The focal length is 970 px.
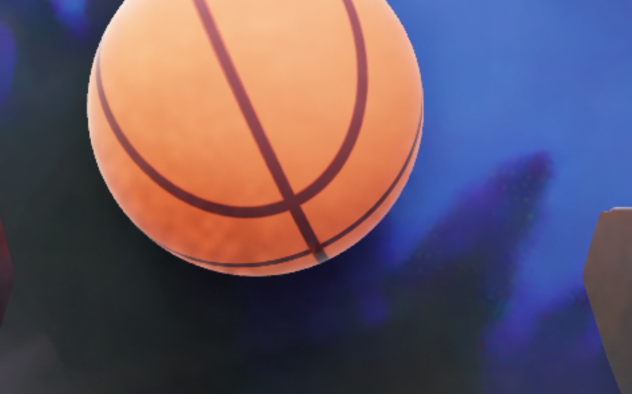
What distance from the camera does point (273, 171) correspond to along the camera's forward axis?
151 millimetres

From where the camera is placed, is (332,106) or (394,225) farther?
(394,225)

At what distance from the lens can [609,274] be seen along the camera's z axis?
116mm

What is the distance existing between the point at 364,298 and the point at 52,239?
69mm

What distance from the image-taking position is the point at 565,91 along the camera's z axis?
21.2 centimetres

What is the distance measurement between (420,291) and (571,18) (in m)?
0.068

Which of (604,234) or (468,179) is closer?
(604,234)

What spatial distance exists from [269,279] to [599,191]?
74 millimetres

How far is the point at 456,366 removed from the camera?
0.691 ft

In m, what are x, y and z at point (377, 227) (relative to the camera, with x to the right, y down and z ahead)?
(0.013, 0.007, 0.210)

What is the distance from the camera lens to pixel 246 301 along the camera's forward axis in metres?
0.209

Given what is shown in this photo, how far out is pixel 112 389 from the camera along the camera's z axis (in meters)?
0.208

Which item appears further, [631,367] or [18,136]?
[18,136]

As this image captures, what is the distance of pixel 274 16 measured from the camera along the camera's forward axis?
151 mm

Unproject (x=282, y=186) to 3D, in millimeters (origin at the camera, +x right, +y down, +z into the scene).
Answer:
(-5, -2, 152)

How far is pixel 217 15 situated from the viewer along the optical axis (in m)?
0.151

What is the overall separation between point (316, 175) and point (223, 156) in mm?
15

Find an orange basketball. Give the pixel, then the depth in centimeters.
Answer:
(221, 147), 14.9 centimeters
